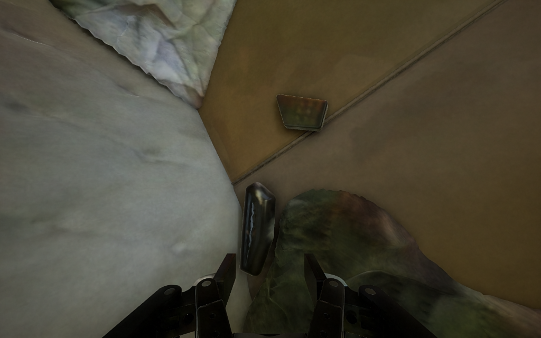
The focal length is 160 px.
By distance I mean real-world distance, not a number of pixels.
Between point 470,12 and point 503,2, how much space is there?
3.0 centimetres

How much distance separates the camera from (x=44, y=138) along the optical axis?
0.193m

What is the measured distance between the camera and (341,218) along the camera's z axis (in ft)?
0.742

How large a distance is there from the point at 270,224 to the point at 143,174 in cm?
21.3

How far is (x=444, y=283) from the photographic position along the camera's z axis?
0.181 metres

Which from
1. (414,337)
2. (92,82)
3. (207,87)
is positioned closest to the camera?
(414,337)

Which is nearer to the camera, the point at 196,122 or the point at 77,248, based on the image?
the point at 77,248

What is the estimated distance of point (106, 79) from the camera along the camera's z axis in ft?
0.955

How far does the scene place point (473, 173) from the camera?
0.605ft

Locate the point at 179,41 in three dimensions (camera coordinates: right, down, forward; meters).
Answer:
(-0.194, -0.272, 0.336)

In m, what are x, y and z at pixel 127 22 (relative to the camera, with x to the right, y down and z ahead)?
(-0.280, -0.287, 0.309)

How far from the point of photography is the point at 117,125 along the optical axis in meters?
0.257

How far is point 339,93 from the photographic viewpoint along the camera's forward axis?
0.261 metres

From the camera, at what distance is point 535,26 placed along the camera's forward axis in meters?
0.181

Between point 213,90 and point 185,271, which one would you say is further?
point 213,90

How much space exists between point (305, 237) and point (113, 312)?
22.9cm

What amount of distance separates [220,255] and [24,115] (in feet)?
1.031

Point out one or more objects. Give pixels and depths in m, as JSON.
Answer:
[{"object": "small dark flat block", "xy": [301, 108], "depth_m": 0.261}, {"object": "dark elongated block", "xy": [254, 206], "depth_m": 0.244}]
